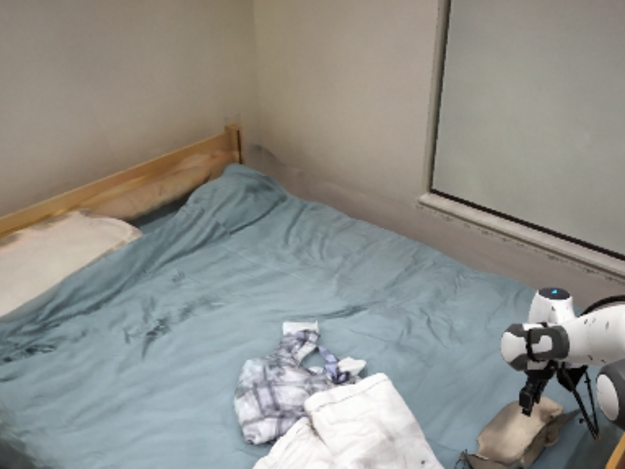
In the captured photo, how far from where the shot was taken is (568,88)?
224.0cm

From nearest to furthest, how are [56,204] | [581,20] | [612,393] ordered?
[612,393] < [581,20] < [56,204]

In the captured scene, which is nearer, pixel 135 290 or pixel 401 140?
pixel 135 290

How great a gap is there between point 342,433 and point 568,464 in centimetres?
57.2

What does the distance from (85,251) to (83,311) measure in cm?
22.6

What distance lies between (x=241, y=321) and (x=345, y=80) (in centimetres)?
134.9

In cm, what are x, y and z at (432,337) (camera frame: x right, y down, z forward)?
(38.1, 32.8, 193.8)

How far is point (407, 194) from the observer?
9.415 ft

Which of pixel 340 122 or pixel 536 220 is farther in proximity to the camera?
pixel 340 122

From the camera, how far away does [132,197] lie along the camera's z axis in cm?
249.0

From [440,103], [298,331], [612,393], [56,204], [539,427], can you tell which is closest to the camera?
[612,393]

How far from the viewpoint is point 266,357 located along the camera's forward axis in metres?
1.843

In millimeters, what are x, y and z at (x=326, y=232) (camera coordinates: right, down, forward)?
(58, -10, 2527)

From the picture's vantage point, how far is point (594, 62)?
2.142 metres

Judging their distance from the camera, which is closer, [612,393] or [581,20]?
[612,393]

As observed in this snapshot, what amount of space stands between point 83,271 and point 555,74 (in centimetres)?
183.0

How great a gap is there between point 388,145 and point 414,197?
27.1 cm

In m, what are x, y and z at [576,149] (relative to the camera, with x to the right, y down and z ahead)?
(1.011, -0.327, 2.312)

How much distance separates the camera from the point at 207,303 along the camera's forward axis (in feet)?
6.908

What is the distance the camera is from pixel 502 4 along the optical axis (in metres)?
2.278

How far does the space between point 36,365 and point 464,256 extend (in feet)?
5.930

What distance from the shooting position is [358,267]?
2273mm

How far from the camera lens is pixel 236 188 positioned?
2531 mm
